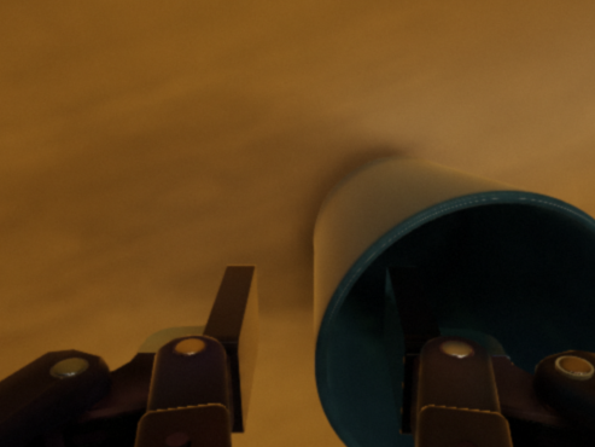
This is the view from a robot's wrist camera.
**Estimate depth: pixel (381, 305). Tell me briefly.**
From the lens, pixel (381, 305) is about 0.217 metres away.

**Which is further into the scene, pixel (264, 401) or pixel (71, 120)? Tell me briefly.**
Of pixel (264, 401) and pixel (71, 120), the camera is farther from pixel (264, 401).

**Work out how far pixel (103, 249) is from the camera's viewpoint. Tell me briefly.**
Relative to the camera, pixel (103, 249) sits at a depth of 0.206 metres.

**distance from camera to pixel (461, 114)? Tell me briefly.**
The camera is separated from pixel (461, 114) by 0.204 metres.

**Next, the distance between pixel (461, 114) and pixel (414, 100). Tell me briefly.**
The direct distance between pixel (461, 114) and pixel (414, 100) works out to 0.018 metres.

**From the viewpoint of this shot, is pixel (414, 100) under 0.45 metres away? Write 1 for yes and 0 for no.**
1

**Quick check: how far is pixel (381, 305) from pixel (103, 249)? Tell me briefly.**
The distance separating pixel (381, 305) and pixel (103, 249) is roughly 0.100 metres.

